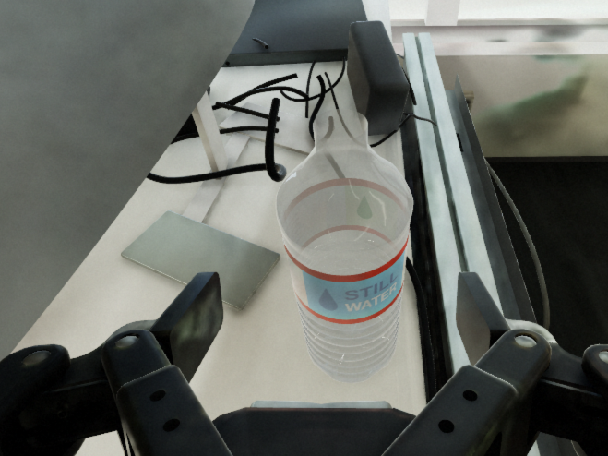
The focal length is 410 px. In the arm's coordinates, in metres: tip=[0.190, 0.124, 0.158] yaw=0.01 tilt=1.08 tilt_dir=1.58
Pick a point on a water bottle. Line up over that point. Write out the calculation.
Water bottle: at (362, 217)
Where the gripper would land: (351, 410)
Offset right in the picture ≈ 0.008 m
Offset up in the picture ≈ 0.024 m
Picture right, in the arm's axes = (cos(yaw), sin(yaw)) = (cos(0.01), sin(0.01)) = (1.000, 0.010)
Picture up, in the arm's axes = (-sin(yaw), cos(yaw)) = (-0.010, 1.000)
Move = offset right × picture right + offset up × picture up = 0.008 × (1.000, 0.010) + 0.024 × (-0.010, 1.000) = (0.008, 0.024) m
Goal = tip + move = (0.190, 0.124) + (0.008, 0.024) = (0.198, 0.148) m
Length of the move = √(0.008² + 0.024²) = 0.025 m
Lined up before moving (within 0.02 m)? 0.025 ≥ 0.02, so no
